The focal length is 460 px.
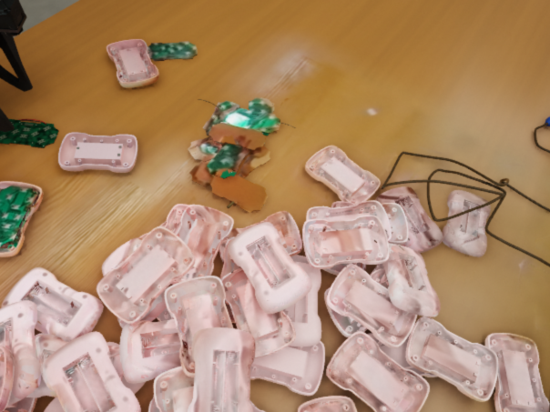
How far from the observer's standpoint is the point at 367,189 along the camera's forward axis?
58.3 cm

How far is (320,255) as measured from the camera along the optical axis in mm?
478

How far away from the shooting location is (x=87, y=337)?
39.9 centimetres

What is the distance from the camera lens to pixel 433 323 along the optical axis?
0.47 meters

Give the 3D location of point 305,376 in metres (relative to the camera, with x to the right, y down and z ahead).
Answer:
(0.029, 0.165, 0.445)

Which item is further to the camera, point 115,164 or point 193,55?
point 193,55

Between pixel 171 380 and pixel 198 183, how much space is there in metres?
0.23

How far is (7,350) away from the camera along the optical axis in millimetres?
375

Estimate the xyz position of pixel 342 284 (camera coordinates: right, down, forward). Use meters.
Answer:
(0.069, 0.080, 0.474)

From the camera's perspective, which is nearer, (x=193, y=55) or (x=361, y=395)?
(x=361, y=395)

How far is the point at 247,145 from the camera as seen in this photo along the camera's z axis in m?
0.58

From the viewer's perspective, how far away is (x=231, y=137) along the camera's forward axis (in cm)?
59.0

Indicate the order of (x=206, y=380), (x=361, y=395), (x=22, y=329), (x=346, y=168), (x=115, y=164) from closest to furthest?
(x=206, y=380) < (x=22, y=329) < (x=361, y=395) < (x=115, y=164) < (x=346, y=168)

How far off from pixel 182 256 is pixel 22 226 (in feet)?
0.59

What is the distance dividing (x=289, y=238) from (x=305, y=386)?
15.4 cm

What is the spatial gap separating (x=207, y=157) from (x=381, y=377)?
32.0 cm

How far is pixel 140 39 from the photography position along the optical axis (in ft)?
2.20

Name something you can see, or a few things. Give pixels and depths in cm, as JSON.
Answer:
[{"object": "heaped housing", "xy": [222, 389], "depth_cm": 37.5}, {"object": "green circuit board", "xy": [22, 133], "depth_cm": 56.6}, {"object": "heaped board", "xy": [207, 150], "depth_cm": 58.1}]
